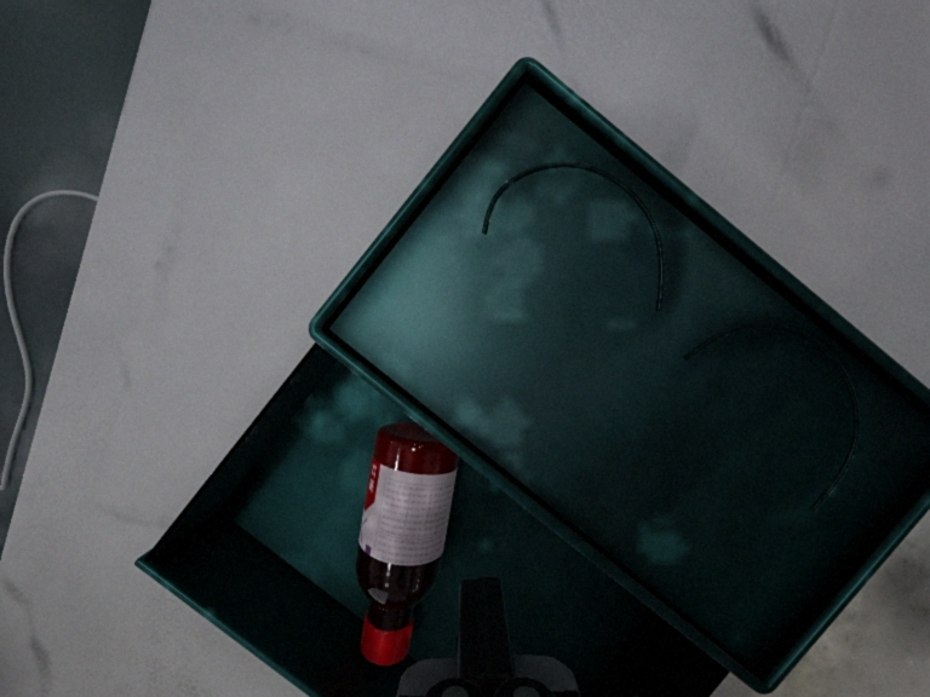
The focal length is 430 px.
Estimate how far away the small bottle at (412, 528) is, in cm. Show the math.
Actual size ≈ 4.2 cm
Edge pixels: (362, 520), (445, 534)
Size in the image = √((445 − 362)² + (534 − 520)²) = 84 px
Depth = focal length × actual size / size in the image = 430 × 4.2 / 84 = 21.5 cm
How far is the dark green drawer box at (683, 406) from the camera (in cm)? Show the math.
Actual size ≈ 24.6 cm
Edge pixels: (413, 191), (882, 564)
Size in the image = √((882 − 413)² + (564 − 191)²) = 599 px
Depth = focal length × actual size / size in the image = 430 × 24.6 / 599 = 17.7 cm
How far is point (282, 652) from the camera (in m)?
0.19
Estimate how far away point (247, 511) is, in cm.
24.2
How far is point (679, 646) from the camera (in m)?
0.22
